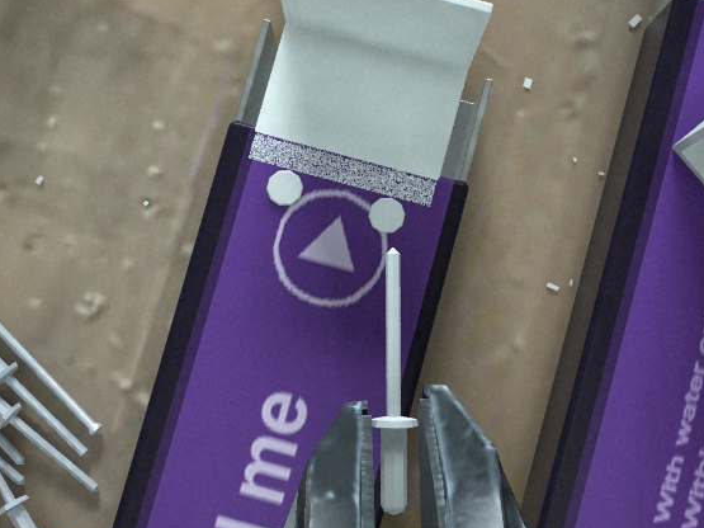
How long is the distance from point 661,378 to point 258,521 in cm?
9.1

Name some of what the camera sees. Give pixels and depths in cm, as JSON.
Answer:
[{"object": "silver pin", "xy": [38, 368], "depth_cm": 19.9}, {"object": "silver rivet", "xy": [388, 456], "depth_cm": 12.7}]

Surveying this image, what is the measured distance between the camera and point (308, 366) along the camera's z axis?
180 mm

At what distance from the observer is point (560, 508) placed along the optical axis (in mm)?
177

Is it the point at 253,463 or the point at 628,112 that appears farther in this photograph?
the point at 628,112

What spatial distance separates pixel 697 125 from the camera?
185mm

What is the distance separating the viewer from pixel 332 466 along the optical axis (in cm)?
11.0

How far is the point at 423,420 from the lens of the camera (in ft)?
0.388

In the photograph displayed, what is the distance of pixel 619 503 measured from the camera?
177mm

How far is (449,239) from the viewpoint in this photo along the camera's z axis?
183 millimetres

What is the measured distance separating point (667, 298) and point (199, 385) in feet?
0.337

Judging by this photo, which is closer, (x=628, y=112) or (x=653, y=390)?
(x=653, y=390)

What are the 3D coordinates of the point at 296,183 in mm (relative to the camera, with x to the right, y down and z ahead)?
(-12, -17, 183)

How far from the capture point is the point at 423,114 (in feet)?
0.608

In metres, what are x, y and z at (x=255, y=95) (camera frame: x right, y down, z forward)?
(-0.022, -0.039, 0.194)

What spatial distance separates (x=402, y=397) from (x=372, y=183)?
47mm
